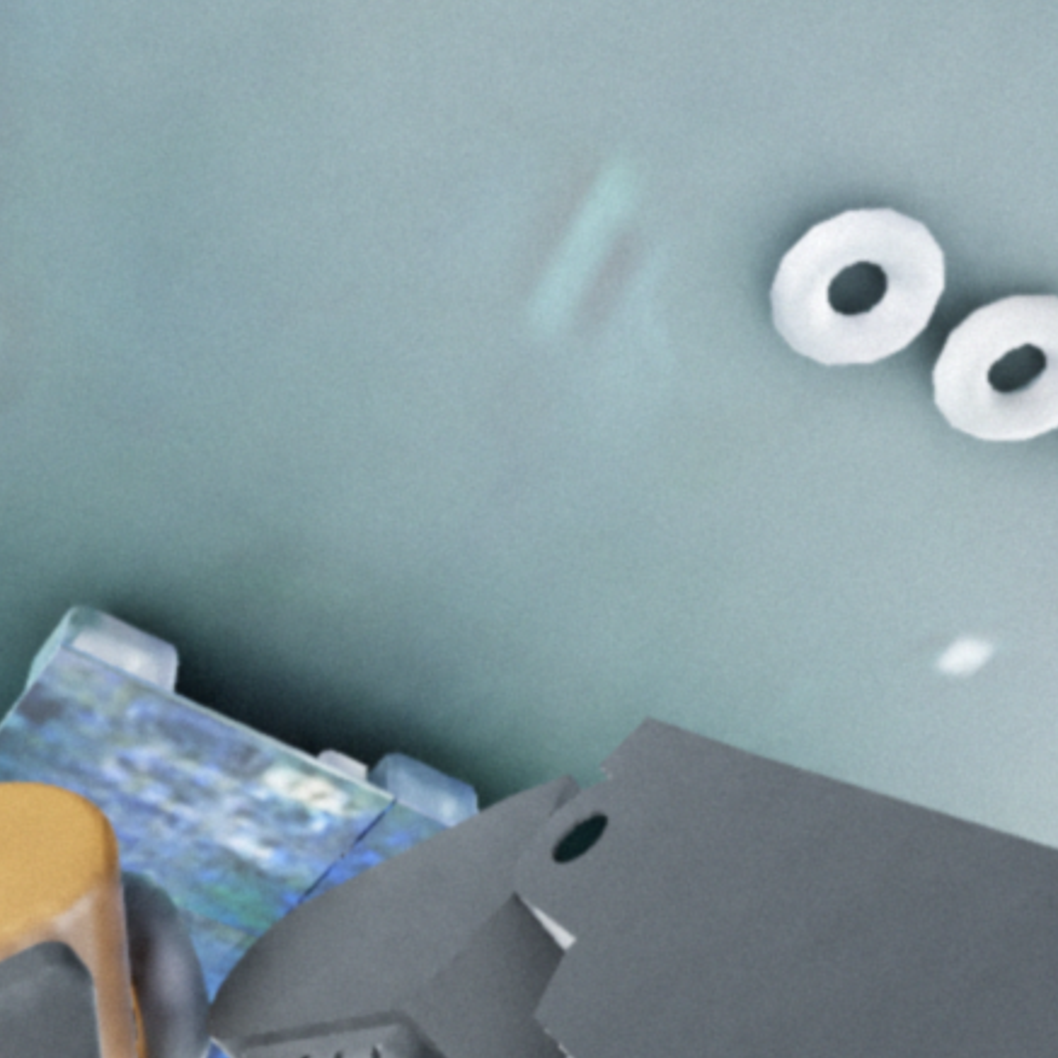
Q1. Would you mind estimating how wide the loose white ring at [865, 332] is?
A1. 0.016 m

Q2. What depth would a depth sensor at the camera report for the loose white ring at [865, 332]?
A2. 0.136 m

